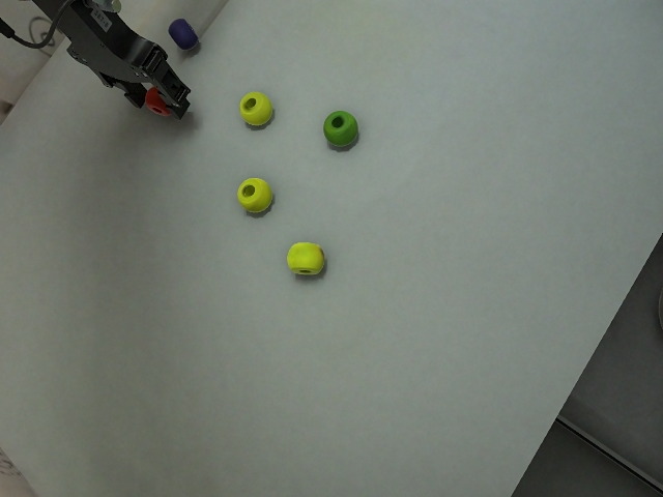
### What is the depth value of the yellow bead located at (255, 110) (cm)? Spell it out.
forty-four centimetres

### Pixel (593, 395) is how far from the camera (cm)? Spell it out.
seventy-four centimetres

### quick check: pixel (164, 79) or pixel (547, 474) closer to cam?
pixel (164, 79)

